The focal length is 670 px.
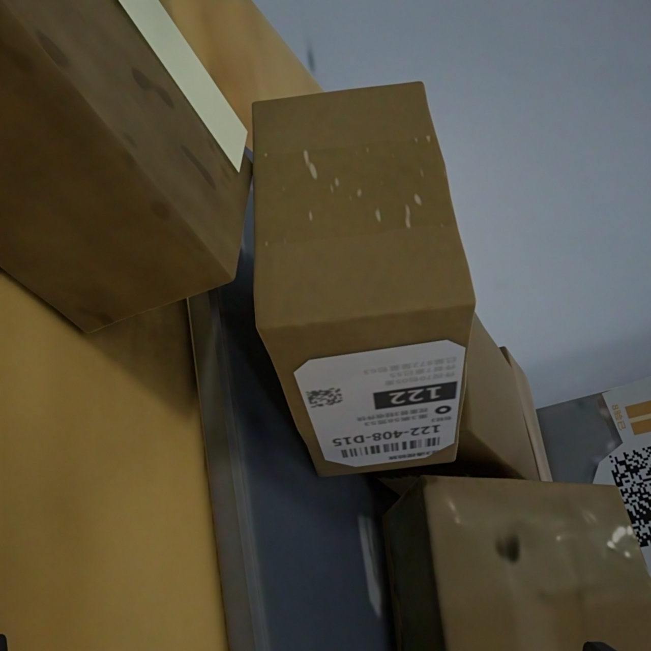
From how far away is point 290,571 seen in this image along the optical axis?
315 millimetres

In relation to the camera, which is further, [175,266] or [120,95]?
[175,266]

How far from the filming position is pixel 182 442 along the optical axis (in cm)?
30.2

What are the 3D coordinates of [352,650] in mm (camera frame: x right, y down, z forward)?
(14, 169, 347)

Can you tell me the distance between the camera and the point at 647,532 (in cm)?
57.6

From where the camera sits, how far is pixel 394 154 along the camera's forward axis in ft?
0.877

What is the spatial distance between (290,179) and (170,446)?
12.7 centimetres

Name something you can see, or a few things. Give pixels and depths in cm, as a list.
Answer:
- brown parcel [352, 213]: 25.5 cm

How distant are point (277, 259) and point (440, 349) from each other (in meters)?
0.070

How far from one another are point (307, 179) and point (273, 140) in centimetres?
2.8

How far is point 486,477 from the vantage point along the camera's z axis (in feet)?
1.469

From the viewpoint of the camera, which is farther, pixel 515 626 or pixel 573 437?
pixel 573 437

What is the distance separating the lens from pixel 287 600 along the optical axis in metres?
0.305

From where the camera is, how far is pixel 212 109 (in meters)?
0.255

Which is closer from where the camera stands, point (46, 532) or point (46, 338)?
point (46, 532)

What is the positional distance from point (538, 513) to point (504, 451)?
4.8 cm

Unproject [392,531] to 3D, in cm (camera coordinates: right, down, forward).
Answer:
(4.2, 12.9, 41.8)

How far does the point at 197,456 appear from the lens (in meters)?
0.308
